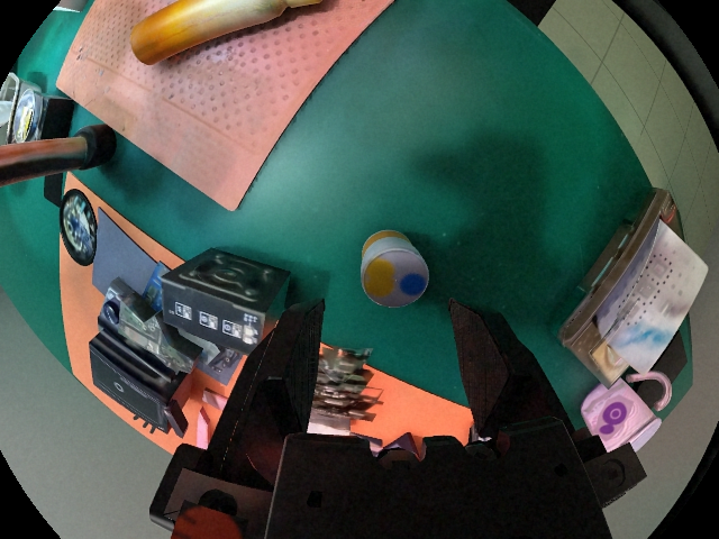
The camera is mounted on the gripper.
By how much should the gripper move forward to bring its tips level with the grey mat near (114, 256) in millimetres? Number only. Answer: 57
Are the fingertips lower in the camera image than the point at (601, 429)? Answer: no
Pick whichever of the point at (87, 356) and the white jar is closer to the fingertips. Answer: white jar
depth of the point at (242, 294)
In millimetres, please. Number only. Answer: 126
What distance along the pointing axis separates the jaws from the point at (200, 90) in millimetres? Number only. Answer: 69
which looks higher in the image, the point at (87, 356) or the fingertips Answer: the fingertips
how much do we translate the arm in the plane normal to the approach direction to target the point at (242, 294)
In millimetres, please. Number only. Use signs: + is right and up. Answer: (-70, -11)
